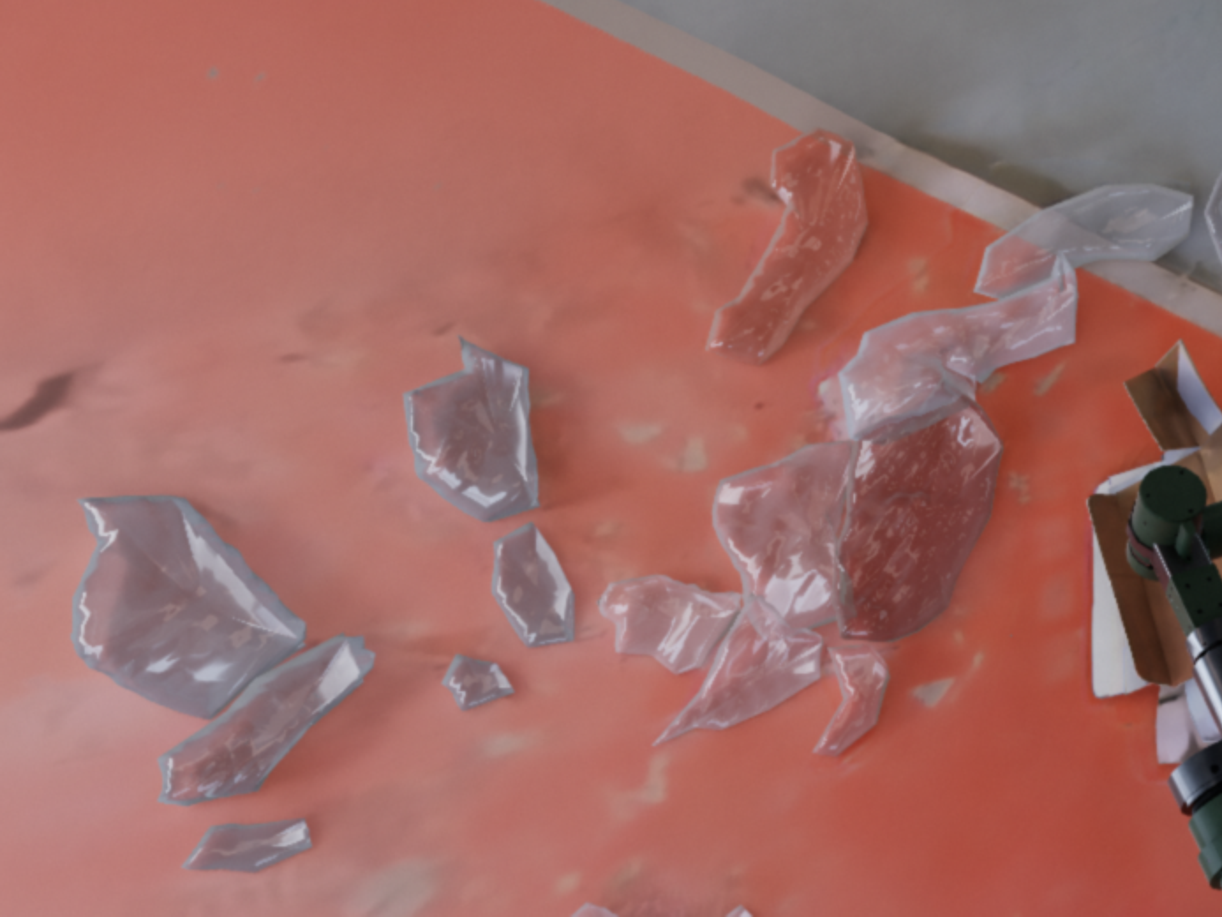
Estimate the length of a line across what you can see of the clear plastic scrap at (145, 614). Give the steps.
Actual size ≈ 19.7 cm
Edges: (88, 668), (225, 541)
Apparent size = √((225 - 88)² + (668 - 541)²) = 187 px
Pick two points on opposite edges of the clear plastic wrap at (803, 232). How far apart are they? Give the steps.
Actual size ≈ 25.0 cm
Edges: (756, 365), (839, 134)
Apparent size = √((839 - 756)² + (365 - 134)²) = 245 px
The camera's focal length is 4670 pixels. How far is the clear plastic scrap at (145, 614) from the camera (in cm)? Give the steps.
Distance = focal length · actual size / apparent size = 4670 · 19.7 / 187 = 492.0 cm
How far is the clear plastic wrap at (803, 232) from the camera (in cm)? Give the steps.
Distance = focal length · actual size / apparent size = 4670 · 25.0 / 245 = 476.5 cm
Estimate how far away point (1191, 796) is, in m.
3.170
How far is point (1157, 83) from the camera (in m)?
4.363
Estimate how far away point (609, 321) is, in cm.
461.5
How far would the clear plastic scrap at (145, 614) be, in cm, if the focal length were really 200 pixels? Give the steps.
Distance = focal length · actual size / apparent size = 200 · 19.7 / 187 = 21.1 cm
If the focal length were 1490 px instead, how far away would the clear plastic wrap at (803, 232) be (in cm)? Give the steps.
Distance = focal length · actual size / apparent size = 1490 · 25.0 / 245 = 152.0 cm
